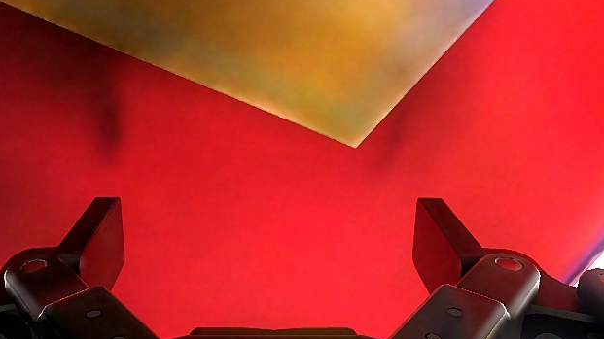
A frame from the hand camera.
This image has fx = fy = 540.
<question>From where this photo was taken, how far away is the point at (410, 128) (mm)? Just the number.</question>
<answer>188</answer>
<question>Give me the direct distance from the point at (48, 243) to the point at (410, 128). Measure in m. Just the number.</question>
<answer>0.15</answer>
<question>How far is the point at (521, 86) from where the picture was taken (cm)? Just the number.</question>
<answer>18</answer>
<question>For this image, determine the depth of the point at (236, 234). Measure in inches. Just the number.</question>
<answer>8</answer>
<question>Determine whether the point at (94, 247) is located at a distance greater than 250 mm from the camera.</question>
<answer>No.</answer>
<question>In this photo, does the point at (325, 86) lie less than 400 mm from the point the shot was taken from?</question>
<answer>Yes.</answer>
